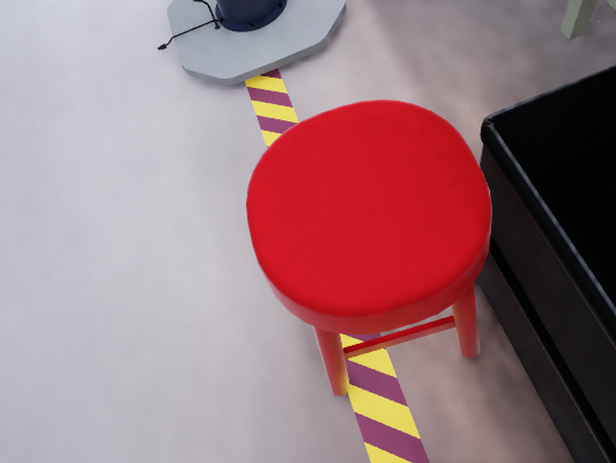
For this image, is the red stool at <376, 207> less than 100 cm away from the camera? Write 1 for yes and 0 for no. 1
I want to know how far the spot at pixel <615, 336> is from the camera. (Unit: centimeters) 51.6
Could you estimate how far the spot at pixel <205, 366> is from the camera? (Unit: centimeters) 102.4
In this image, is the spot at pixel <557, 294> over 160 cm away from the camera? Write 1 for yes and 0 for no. 0
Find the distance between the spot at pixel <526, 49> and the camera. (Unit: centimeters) 121.9
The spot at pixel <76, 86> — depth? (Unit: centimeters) 149.1
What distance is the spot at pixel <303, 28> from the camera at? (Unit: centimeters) 134.8
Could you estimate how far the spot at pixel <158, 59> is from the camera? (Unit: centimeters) 147.0
